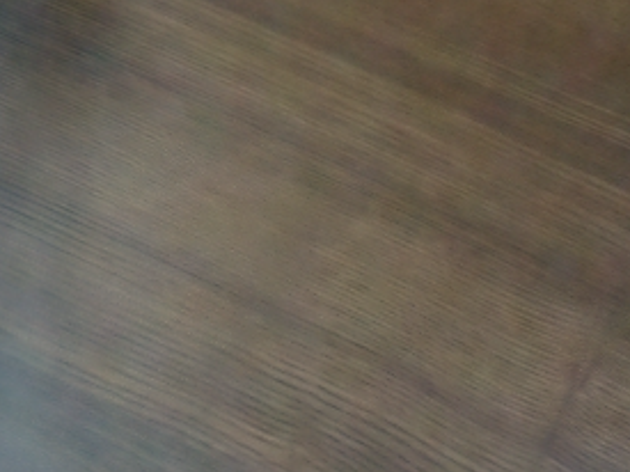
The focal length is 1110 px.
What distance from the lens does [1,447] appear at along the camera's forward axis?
0.365 m

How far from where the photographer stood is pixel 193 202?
1.299ft

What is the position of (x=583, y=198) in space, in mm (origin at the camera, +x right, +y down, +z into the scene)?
(95, -13, 404)

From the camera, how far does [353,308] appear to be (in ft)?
1.269

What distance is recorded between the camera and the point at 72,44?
1.356ft

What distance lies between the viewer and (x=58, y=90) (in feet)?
1.336

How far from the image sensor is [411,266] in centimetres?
39.3

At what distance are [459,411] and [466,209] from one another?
0.072 meters

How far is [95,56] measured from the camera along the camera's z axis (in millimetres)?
412

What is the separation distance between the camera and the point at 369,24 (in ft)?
1.383

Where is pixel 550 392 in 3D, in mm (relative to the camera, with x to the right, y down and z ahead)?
(80, 53, 381)

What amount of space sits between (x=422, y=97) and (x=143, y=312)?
0.129 metres

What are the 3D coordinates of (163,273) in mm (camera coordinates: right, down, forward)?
(-53, 13, 387)

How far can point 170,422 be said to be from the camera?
37.1 cm

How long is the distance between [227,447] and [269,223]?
0.081 metres
